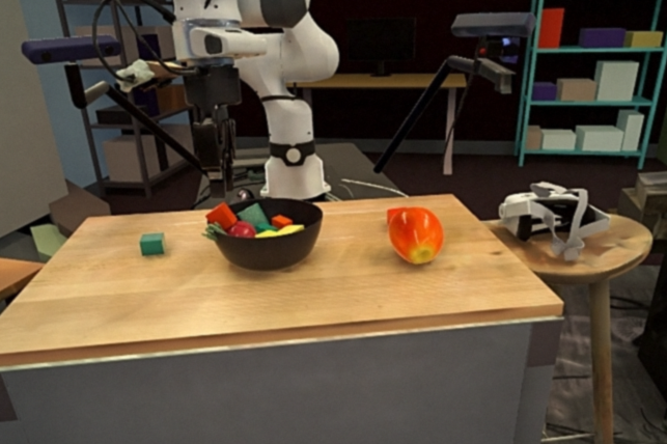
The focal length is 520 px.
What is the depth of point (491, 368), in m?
0.685
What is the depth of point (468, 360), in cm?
67.4
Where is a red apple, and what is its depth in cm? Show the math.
Position in the image: (423, 238)
Endpoints: (403, 209), (429, 260)
Size in pixels = sqrt((429 - 403)^2 + (260 - 209)^2) = 57 px
Real size ≈ 8.4 cm
Depth = focal length * real size / size in pixels = 520 * 8.4 / 57 = 76.6 cm
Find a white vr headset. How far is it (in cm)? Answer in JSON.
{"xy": [560, 201], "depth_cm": 111.8}
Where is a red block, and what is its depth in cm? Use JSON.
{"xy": [222, 212], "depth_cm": 75.5}
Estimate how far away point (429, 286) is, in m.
0.708
